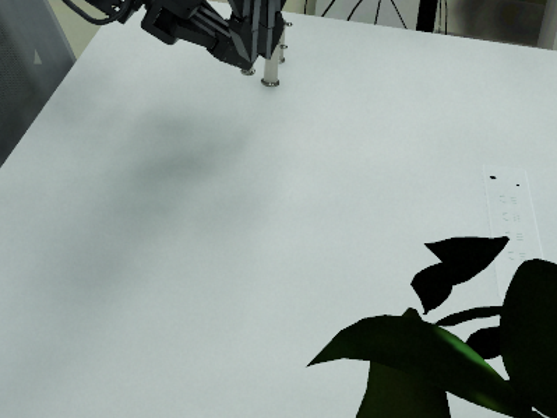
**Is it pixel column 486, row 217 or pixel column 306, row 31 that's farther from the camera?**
It would be pixel column 306, row 31.

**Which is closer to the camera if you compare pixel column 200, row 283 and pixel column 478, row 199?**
Pixel column 200, row 283 is closer.

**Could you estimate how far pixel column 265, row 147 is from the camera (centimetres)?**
Around 126.9cm.

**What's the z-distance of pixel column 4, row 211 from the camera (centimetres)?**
It's roughly 110.5cm from the lens.

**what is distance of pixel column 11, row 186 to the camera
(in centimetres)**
Its depth is about 114.8cm.

